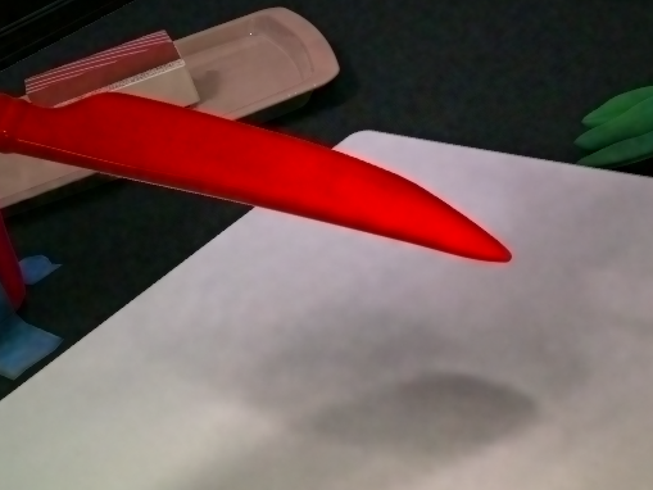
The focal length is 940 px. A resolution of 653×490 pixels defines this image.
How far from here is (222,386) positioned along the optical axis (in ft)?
1.009

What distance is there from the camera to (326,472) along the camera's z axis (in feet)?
0.858

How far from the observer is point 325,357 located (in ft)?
0.998

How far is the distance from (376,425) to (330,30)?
352mm

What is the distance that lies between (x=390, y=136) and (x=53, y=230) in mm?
161

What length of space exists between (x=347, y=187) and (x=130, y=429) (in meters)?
0.111

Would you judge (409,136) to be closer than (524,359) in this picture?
No

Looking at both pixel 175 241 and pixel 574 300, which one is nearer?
pixel 574 300

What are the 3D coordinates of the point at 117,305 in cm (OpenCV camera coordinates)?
(-8.1, 2.4, 38.0)

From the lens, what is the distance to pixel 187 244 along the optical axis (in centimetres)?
40.5

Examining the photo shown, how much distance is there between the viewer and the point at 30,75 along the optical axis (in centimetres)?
65.4

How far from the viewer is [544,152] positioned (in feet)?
1.261

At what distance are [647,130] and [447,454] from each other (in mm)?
161

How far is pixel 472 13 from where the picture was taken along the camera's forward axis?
53.4 cm

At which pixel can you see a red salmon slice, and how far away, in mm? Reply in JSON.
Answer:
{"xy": [103, 75], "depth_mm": 509}

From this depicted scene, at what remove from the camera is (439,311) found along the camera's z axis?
0.306m

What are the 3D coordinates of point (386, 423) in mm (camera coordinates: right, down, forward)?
(17, 52, 270)

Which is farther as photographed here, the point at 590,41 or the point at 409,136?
the point at 590,41
